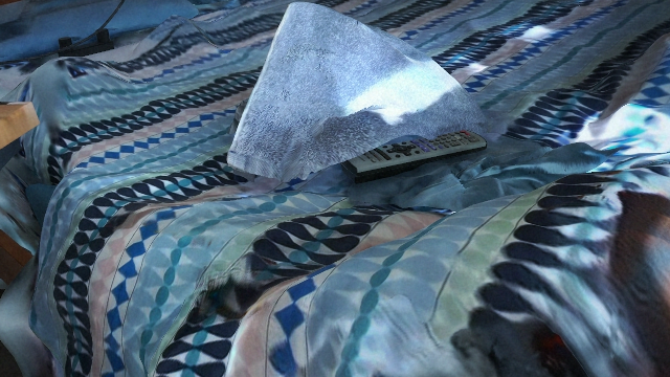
Operator: Which has more distance from the camera: the spot at 431,197 or the spot at 2,32? Answer in a sentence.
Robot: The more distant is the spot at 2,32.
Operator: Looking at this photo, what's the depth of the spot at 302,5? Tell me briefly.
Robot: Somewhere near 77.9 cm.
Operator: Checking: how far is the remote control located at 357,172 from the spot at 302,5? Tell me briefly.
Robot: About 22.5 cm, straight-line.
Operator: How far apart, point to point, are the spot at 2,32 and the spot at 431,197? Tell me briefly.
Robot: Roughly 126.5 cm in a straight line.
Operator: From where the camera sits, does the spot at 3,52 lie nearer than the spot at 239,139?
Robot: No.
